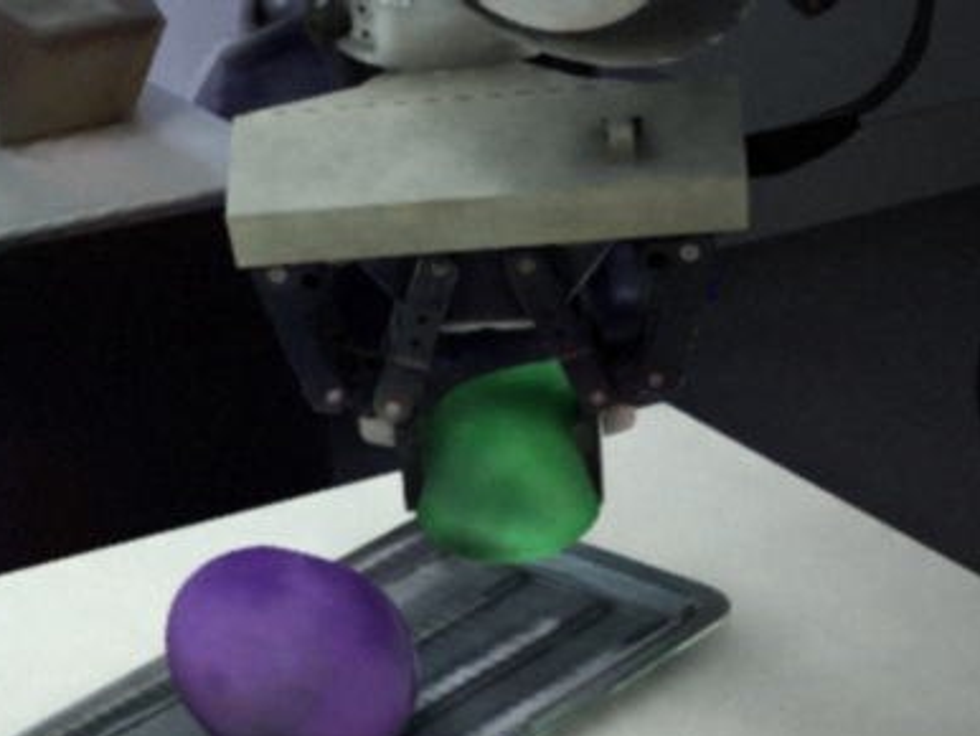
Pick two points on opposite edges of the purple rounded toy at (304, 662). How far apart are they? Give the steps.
Physical size ≈ 8.0 cm
Edge pixels: (168, 662), (418, 662)
Apparent size = 418 - 168 = 250 px
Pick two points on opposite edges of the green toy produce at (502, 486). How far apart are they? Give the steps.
Physical size ≈ 6.1 cm
Edge pixels: (476, 378), (521, 562)
Apparent size = √((521 - 476)² + (562 - 378)²) = 189 px
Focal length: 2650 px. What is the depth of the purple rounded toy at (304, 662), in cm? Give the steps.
Distance = focal length × physical size / apparent size = 2650 × 8.0 / 250 = 84.8 cm
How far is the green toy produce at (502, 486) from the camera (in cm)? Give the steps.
Distance = focal length × physical size / apparent size = 2650 × 6.1 / 189 = 85.5 cm
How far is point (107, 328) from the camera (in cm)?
261.7
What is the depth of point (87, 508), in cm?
267.1
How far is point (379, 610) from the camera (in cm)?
83.0
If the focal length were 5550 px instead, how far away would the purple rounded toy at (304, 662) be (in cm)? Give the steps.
Distance = focal length × physical size / apparent size = 5550 × 8.0 / 250 = 177.6 cm
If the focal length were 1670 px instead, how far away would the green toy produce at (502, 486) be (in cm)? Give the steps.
Distance = focal length × physical size / apparent size = 1670 × 6.1 / 189 = 53.9 cm
